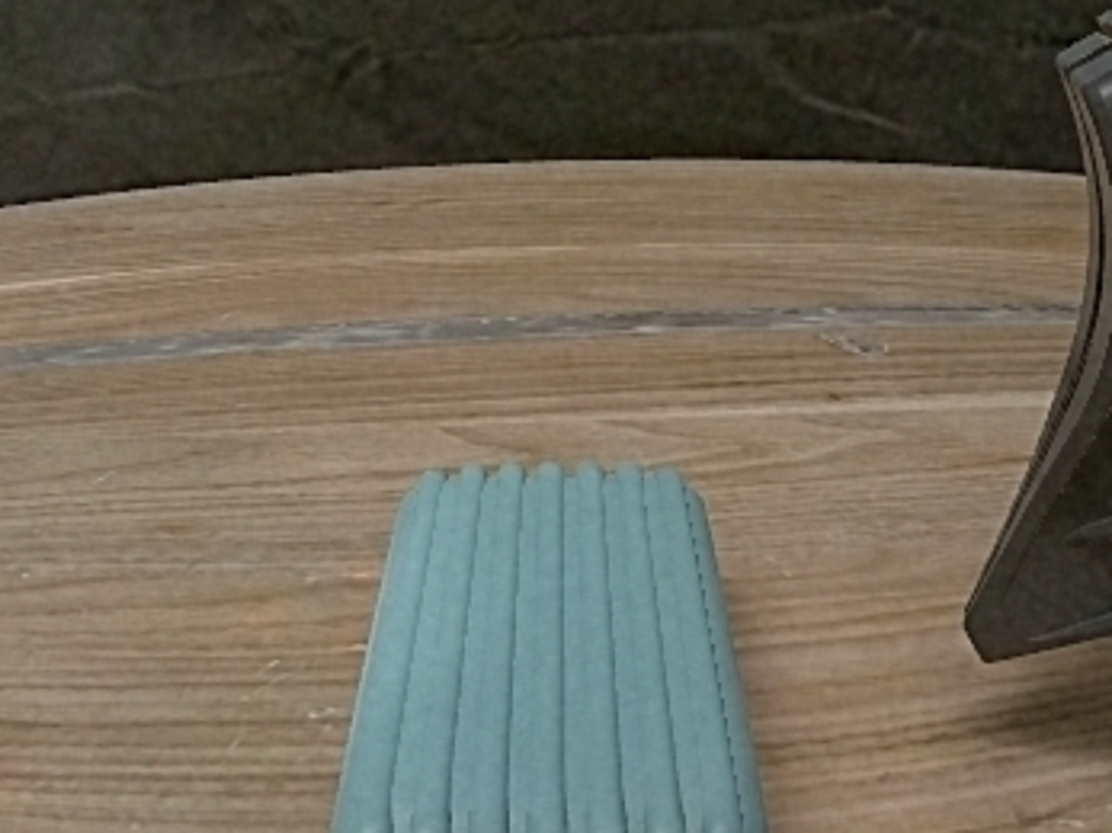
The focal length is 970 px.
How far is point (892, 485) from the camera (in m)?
0.306
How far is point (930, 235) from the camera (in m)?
0.514
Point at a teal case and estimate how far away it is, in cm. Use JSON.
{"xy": [568, 754], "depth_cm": 15.9}
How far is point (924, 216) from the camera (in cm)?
54.4
